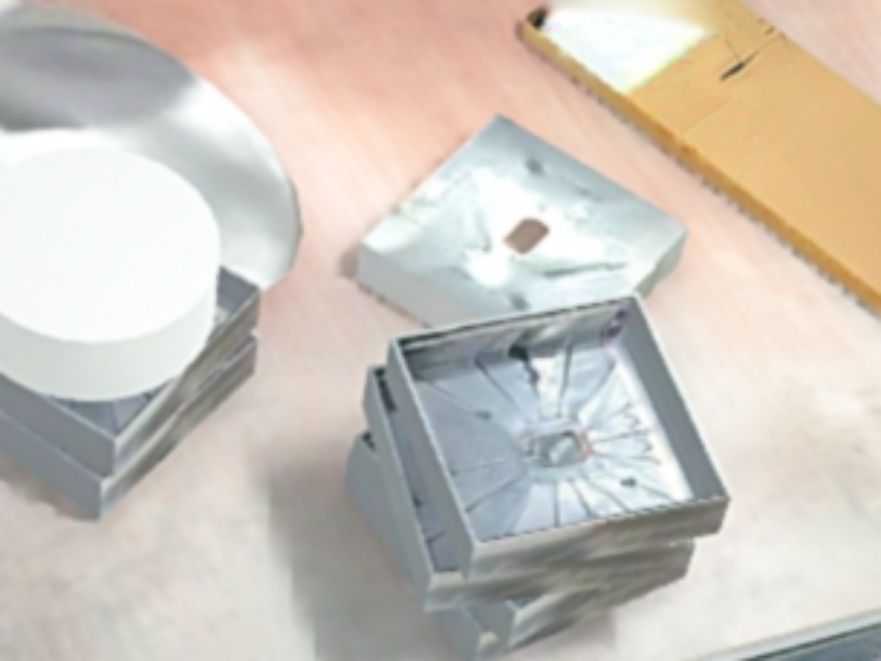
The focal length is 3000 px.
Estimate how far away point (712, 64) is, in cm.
175.8
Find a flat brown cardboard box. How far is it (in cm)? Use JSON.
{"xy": [743, 70], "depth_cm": 175.7}
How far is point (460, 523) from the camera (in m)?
1.42
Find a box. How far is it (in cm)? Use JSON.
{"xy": [472, 370], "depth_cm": 150.2}
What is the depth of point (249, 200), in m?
1.66
